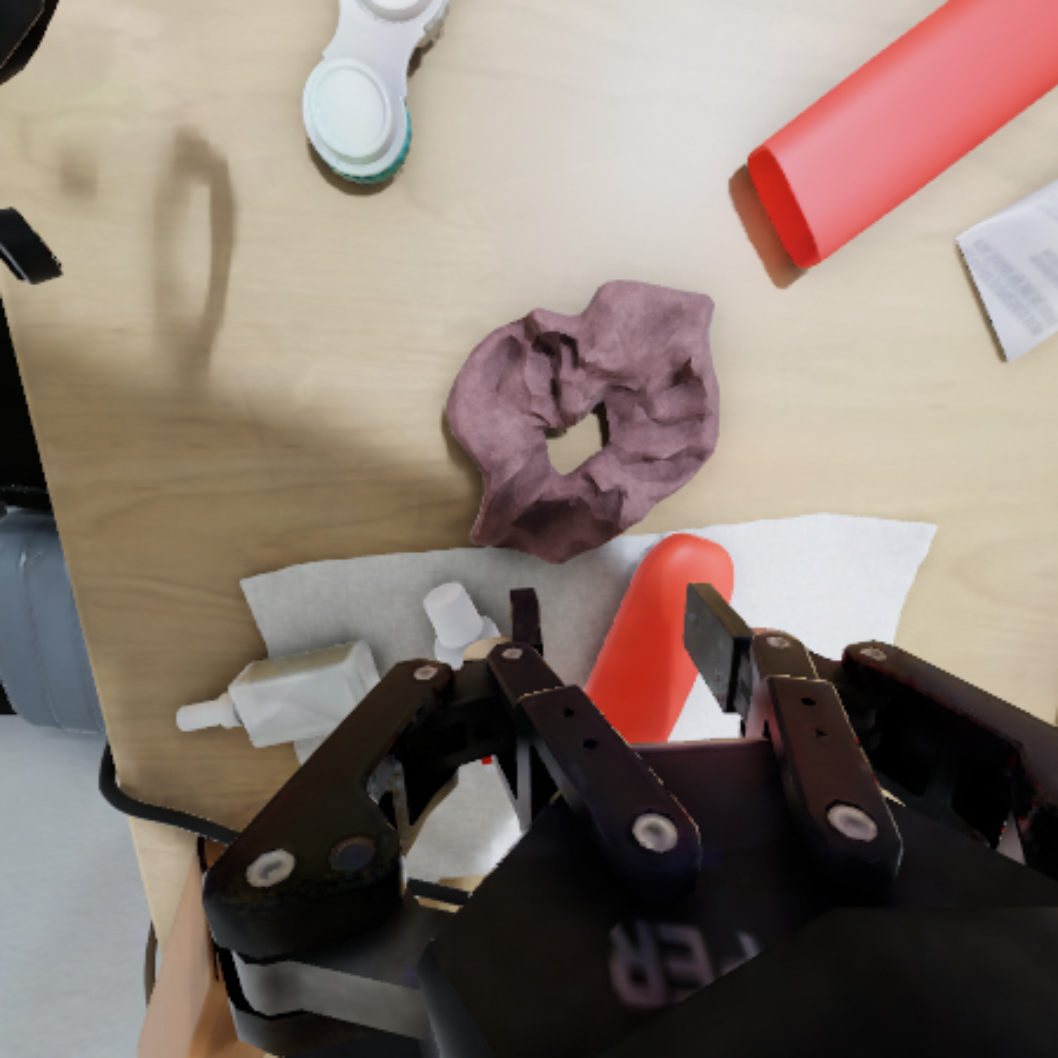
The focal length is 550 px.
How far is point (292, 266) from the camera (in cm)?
18.7
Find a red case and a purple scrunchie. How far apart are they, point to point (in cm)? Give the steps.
Red case: pixel (998, 38), depth ≈ 16.1 cm
Purple scrunchie: pixel (574, 360), depth ≈ 18.0 cm
Gap in the image plane ≈ 15.0 cm
Depth gap = 18.0 − 16.1 = 1.9 cm
Straight-line distance = √(gap in the image plane² + depth gap²) = √(15.0² + 1.9²) = 15.1 cm
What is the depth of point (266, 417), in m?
0.203
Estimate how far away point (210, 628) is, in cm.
23.0
